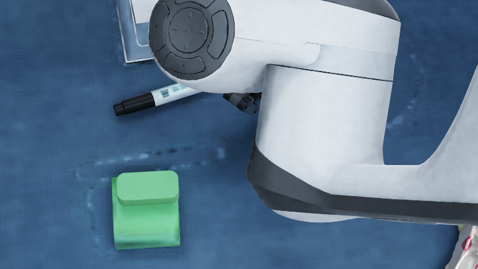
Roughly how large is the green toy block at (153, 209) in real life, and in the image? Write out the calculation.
Actual size ≈ 6.4 cm
Opposite edges: (112, 211), (178, 208)
Size in the image = sqrt((178 - 112)^2 + (211 - 208)^2) = 66 px
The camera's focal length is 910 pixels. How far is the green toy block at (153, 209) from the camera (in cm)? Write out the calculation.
Distance = focal length * actual size / size in the image = 910 * 6.4 / 66 = 88.2 cm
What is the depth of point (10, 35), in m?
0.987
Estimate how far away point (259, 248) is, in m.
0.910
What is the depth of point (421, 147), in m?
0.963
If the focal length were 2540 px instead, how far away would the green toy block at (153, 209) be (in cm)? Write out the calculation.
Distance = focal length * actual size / size in the image = 2540 * 6.4 / 66 = 246.3 cm
